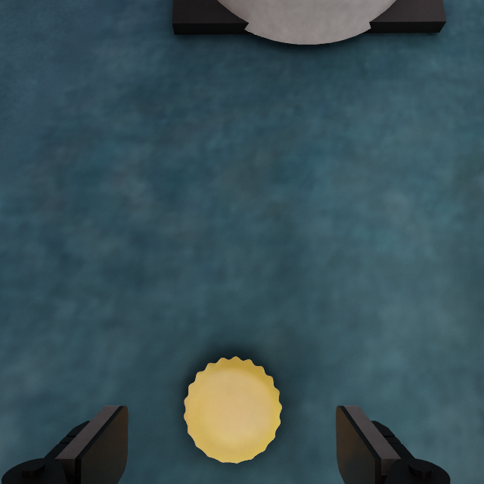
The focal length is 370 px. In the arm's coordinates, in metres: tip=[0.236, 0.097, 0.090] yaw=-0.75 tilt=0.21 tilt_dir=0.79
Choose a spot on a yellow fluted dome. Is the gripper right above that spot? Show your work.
Yellow fluted dome: pixel (236, 427)
Where the gripper would land: (233, 414)
Gap right in the image ~ 0.001 m
Gap up in the image ~ -0.006 m
Image right, in the arm's axes = (cos(yaw), sin(yaw)) = (cos(-0.75), sin(-0.75)) = (0.732, -0.682)
Image up, in the arm's axes = (-sin(yaw), cos(yaw)) = (0.682, 0.732)
Move = gap right * image right + gap up * image up = 0.001 * (0.732, -0.682) + (-0.006) * (0.682, 0.732) = (-0.003, -0.005) m
New position = tip + move = (0.236, 0.097) + (-0.003, -0.005) = (0.233, 0.092) m
Distance to move = sqrt((-0.003)**2 + (-0.005)**2) = 0.006 m
Lined up (within 0.02 m)? 0.006 < 0.02, so yes
